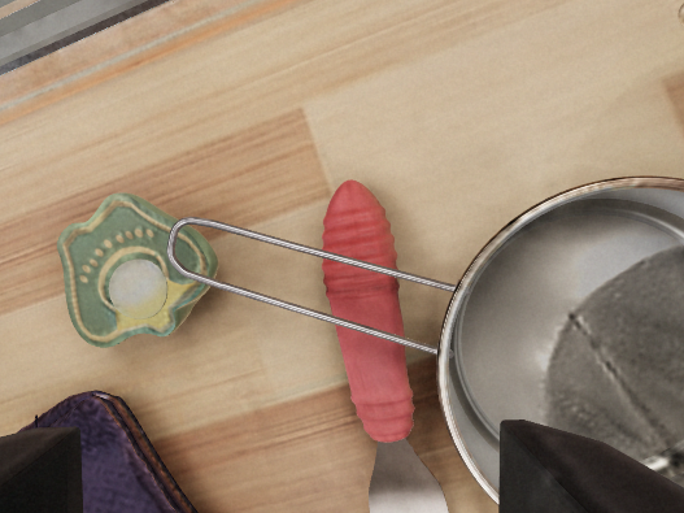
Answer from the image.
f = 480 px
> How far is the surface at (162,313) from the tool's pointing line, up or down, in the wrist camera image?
up by 1.1 cm
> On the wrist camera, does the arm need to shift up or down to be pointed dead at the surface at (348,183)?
up
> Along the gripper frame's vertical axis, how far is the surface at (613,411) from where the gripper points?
down by 2.0 cm
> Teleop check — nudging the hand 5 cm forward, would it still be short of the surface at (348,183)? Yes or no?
yes
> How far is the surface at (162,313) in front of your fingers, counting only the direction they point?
7.4 cm
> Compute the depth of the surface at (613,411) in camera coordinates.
14.6 cm
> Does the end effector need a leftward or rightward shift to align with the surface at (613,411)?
right
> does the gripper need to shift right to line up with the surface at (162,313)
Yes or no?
no
